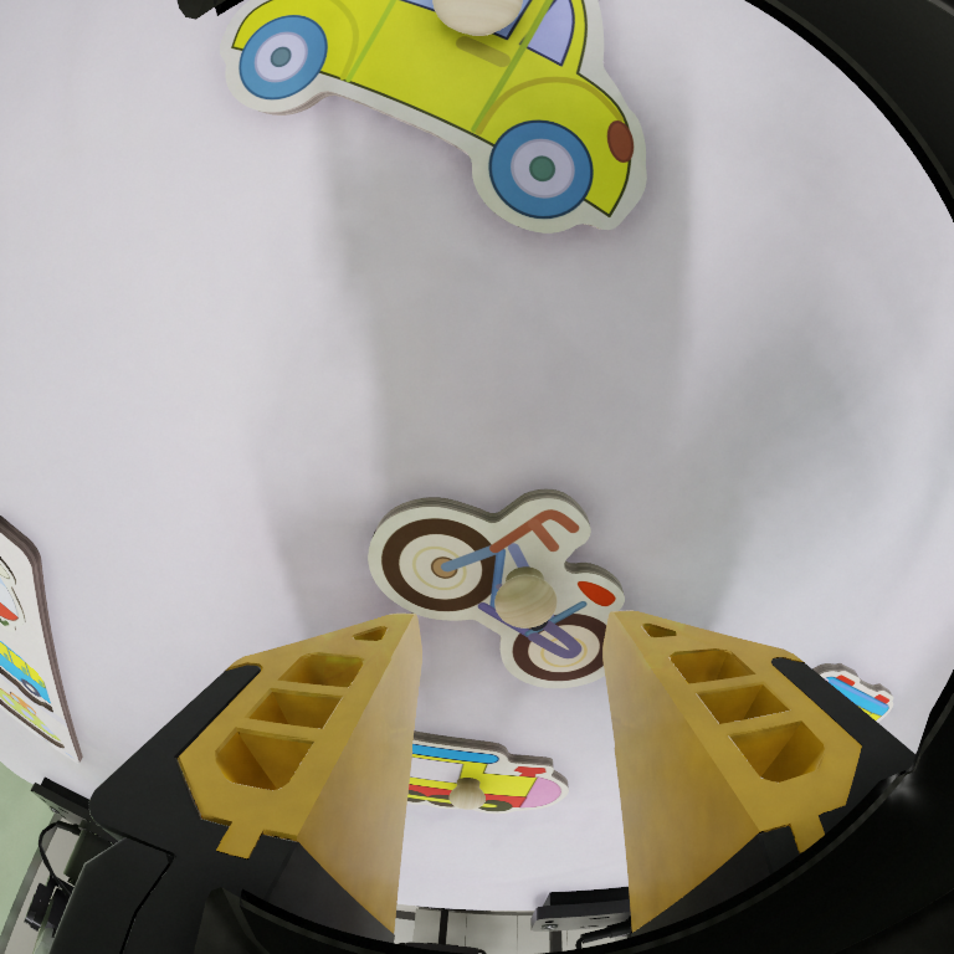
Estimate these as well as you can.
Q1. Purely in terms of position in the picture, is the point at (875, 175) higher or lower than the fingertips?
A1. The point at (875, 175) is higher in the picture.

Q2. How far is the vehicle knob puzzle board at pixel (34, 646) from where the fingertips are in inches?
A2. The gap from the gripper tips to the vehicle knob puzzle board at pixel (34, 646) is around 7.9 inches.

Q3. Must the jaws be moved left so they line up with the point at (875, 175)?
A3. No.

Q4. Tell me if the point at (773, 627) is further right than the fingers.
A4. Yes.

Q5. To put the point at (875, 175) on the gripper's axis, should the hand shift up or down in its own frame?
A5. In the end effector's frame, pointing straight at the point at (875, 175) requires the gripper to move up.

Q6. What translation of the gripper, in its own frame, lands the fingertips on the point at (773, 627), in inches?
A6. In the gripper's frame, the offset from the fingertips to the point at (773, 627) is 2.9 inches right, 0.7 inches down and 0.5 inches forward.

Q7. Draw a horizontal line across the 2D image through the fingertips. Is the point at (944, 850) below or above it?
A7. In the 2D image, the point at (944, 850) is below the fingertips.

